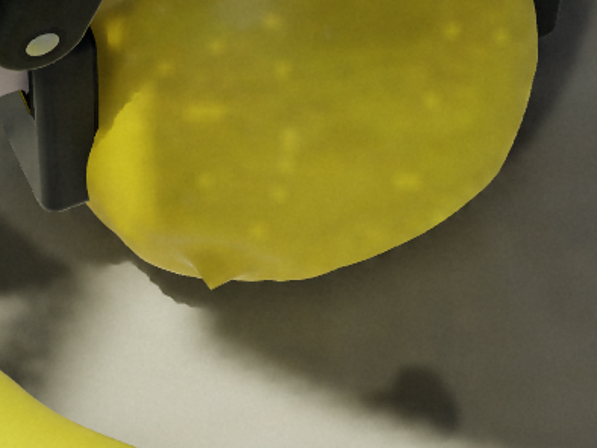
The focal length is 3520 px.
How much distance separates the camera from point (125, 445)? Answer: Roughly 15.8 inches.
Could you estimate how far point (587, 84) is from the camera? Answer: About 18.2 inches from the camera.
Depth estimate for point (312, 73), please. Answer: Depth: 16.0 inches.
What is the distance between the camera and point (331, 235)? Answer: It's roughly 16.5 inches from the lens.
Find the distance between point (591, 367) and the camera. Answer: Maybe 17.4 inches.
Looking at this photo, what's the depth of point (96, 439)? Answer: Around 15.8 inches.
